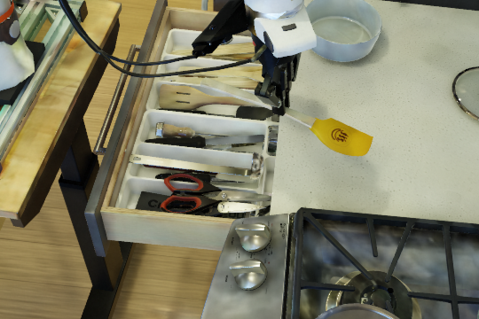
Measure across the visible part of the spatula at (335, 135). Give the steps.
Physical size ≈ 15.3 cm
Opposite edges: (285, 112), (368, 150)
Size in pixels = √((368 − 285)² + (150 − 112)²) = 91 px
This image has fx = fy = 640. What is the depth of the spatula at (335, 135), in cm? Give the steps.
Depth = focal length × physical size ÷ size in pixels = 640 × 15.3 ÷ 91 = 107.6 cm
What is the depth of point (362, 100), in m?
1.338
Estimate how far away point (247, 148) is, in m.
1.422
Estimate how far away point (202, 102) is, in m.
1.458
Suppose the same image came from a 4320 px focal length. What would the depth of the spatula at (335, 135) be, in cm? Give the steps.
Depth = focal length × physical size ÷ size in pixels = 4320 × 15.3 ÷ 91 = 726.3 cm
